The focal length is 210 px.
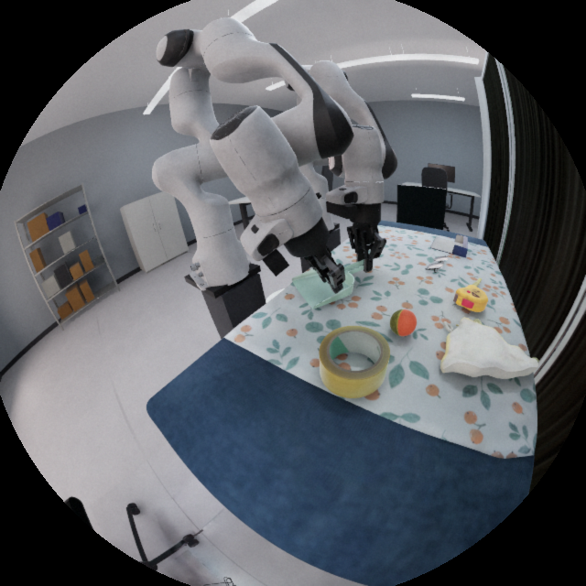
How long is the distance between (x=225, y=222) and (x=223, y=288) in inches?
6.85

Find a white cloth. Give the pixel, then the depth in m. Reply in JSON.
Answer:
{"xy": [474, 360], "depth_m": 0.227}

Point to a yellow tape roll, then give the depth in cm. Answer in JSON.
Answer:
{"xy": [330, 343], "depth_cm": 29.6}

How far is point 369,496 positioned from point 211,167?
2.129 feet

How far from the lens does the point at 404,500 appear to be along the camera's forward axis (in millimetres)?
130

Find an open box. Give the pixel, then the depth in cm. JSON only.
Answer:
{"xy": [438, 243], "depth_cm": 68.3}

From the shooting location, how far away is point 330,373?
9.99 inches

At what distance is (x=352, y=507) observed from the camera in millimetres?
139

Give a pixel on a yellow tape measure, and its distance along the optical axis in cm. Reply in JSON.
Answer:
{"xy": [476, 302], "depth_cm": 33.7}

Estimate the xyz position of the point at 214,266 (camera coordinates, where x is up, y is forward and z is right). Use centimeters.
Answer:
(6.9, 53.7, -20.7)

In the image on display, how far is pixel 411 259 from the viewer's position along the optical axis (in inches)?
23.36

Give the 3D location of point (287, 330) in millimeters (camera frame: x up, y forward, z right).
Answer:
(-71, 403, -10)

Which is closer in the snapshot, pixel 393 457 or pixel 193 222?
pixel 393 457

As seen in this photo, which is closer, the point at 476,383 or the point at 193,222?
the point at 476,383

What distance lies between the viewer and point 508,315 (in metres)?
0.314

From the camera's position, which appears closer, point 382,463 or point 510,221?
point 382,463

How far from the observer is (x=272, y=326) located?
0.417 metres

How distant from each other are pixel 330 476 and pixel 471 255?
2.623 ft

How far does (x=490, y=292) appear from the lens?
15.55 inches

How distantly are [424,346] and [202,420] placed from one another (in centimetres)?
37.5

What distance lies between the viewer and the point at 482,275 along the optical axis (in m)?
0.465
